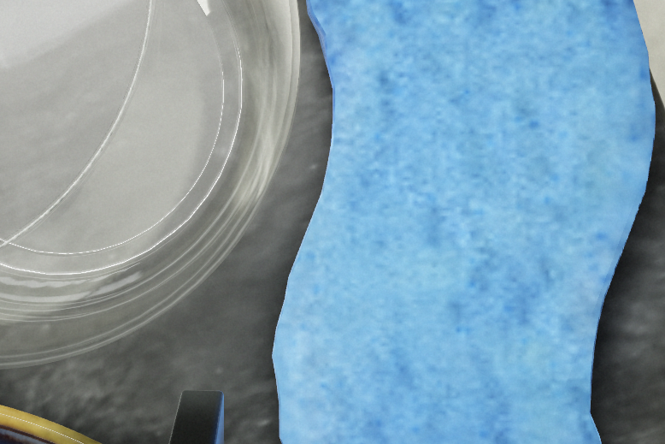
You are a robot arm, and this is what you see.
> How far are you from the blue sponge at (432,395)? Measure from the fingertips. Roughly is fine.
I estimate 3 cm.
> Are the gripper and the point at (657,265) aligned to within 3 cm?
No.
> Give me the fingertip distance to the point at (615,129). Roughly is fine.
I'd put it at 7 cm.
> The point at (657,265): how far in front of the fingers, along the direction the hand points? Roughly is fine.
The point at (657,265) is 5 cm ahead.
